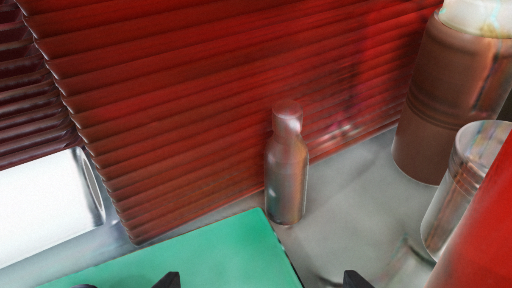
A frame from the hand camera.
jaw alignment to the surface at column 21, row 104 (millimeters; use signs: + is right and down) = [-178, -7]
fingers to the surface at column 21, row 104 forward along the approach axis (millimeters) = 172
gripper approach offset of the bottle at column 285, row 186 (millimeters) = 141
gripper advance to level with the surface at column 220, row 231 (millimeters) = 141
